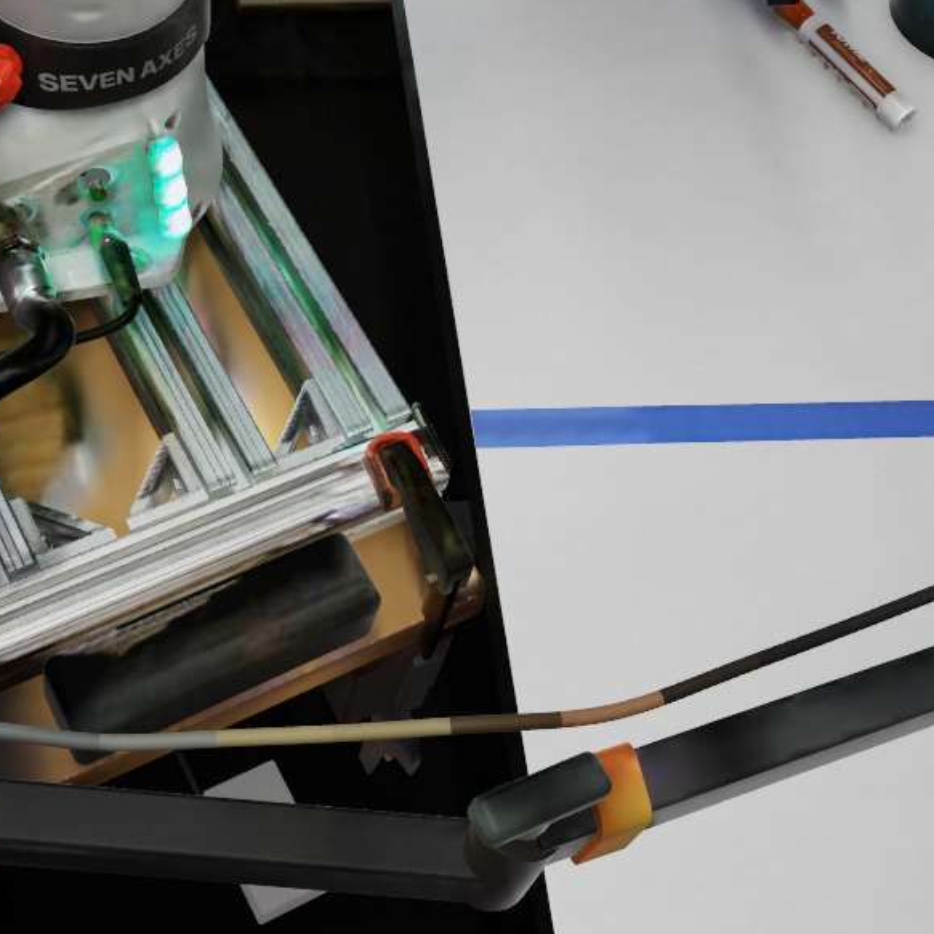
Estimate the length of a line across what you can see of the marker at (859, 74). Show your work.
Actual span ≈ 9.3 cm
Edge pixels: (805, 20), (909, 123)
Span in pixels = √((909 − 805)² + (123 − 20)²) = 146 px
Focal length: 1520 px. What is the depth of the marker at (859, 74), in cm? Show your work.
Depth = focal length × actual span ÷ span in pixels = 1520 × 9.3 ÷ 146 = 96.8 cm
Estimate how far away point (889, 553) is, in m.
0.79
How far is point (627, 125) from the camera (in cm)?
92.0
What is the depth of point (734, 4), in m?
0.99
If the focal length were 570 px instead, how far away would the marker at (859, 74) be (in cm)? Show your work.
Depth = focal length × actual span ÷ span in pixels = 570 × 9.3 ÷ 146 = 36.3 cm
